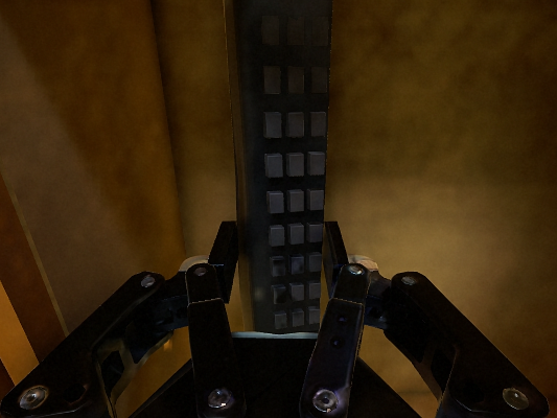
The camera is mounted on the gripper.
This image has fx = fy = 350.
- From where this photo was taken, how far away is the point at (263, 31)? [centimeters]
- 12.4 centimeters.
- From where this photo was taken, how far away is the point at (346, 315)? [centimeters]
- 10.8 centimeters.
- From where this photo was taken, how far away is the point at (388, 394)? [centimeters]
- 9.3 centimeters.
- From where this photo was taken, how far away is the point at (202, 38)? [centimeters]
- 17.5 centimeters.
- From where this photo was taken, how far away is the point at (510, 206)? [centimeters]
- 20.9 centimeters.
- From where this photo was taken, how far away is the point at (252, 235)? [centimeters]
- 16.5 centimeters.
